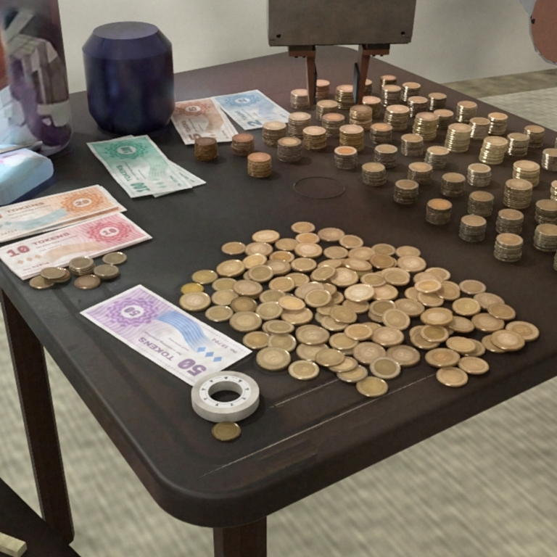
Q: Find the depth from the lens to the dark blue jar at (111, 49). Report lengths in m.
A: 1.052
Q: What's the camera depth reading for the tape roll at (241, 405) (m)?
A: 0.643
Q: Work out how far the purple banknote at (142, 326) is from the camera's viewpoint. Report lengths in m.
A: 0.744
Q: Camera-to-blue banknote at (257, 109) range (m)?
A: 1.187
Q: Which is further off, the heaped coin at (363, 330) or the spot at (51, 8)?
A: spot at (51, 8)
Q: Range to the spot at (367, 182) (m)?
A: 0.985
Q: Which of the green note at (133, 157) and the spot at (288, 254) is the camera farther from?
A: green note at (133, 157)
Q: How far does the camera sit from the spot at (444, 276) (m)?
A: 0.813
